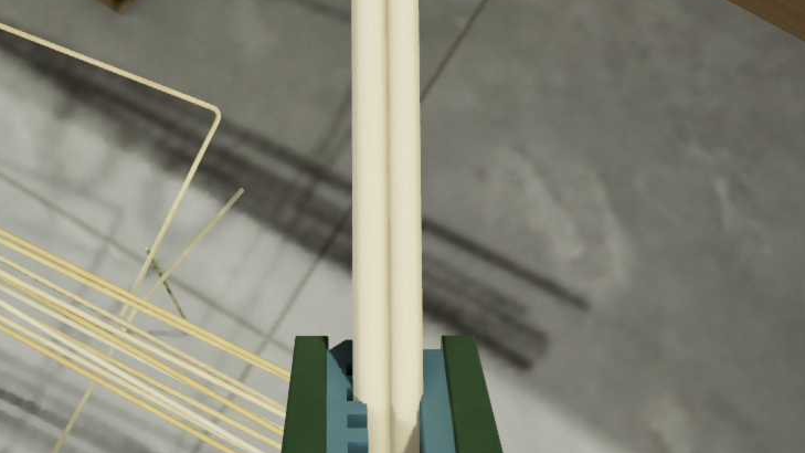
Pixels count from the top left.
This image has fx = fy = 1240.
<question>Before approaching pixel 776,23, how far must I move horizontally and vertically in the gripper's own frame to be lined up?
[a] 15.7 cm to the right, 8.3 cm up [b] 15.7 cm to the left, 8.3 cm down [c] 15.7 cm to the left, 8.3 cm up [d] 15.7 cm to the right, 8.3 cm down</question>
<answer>d</answer>
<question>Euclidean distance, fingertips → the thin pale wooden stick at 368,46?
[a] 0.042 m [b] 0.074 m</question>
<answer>a</answer>
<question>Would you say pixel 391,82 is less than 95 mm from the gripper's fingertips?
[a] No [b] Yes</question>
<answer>b</answer>
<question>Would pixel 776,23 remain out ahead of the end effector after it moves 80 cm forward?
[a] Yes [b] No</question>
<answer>b</answer>
